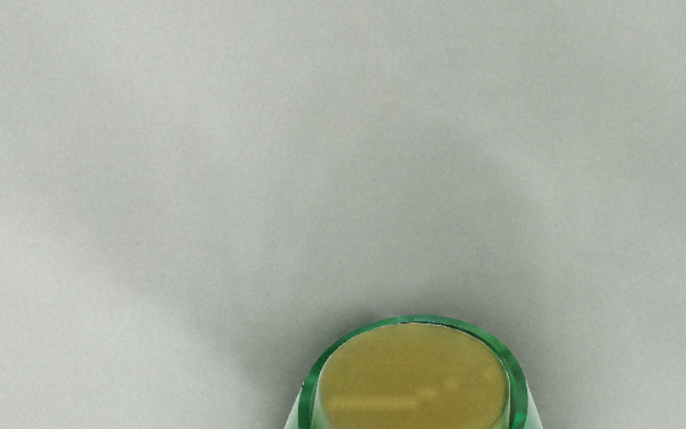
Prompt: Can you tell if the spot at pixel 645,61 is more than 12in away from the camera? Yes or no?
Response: No.

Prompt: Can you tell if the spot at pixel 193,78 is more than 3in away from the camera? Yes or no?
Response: Yes.

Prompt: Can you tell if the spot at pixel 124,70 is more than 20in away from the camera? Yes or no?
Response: No.

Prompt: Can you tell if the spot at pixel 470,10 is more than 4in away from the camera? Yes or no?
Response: Yes.

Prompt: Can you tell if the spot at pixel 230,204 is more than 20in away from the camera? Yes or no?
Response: No.

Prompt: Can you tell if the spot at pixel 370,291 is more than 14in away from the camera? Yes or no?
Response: No.

